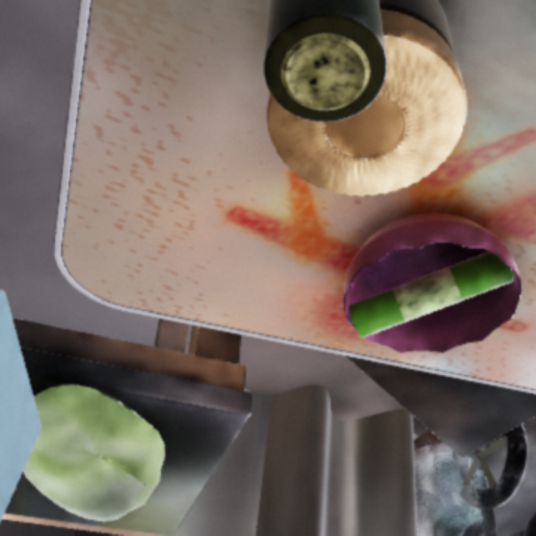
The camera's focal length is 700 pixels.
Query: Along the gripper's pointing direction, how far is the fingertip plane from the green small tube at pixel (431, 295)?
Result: 16.0 cm
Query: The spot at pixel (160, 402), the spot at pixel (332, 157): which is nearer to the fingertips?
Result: the spot at pixel (332, 157)
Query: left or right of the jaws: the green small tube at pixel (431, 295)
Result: right
